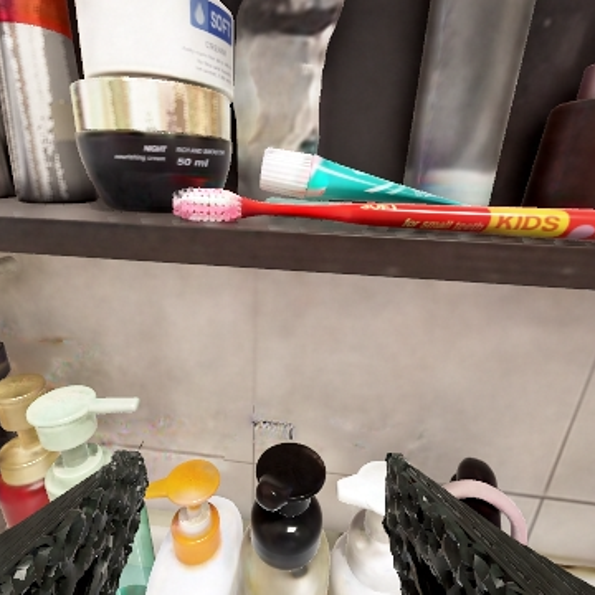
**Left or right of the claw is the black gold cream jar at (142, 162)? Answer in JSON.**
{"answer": "left"}

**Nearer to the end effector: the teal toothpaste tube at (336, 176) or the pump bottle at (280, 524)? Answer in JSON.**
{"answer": "teal toothpaste tube"}

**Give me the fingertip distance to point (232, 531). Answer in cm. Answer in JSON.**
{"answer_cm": 19}

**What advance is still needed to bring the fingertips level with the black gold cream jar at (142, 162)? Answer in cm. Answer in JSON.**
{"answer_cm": 9}

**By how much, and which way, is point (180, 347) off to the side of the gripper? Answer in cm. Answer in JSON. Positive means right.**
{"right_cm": -7}

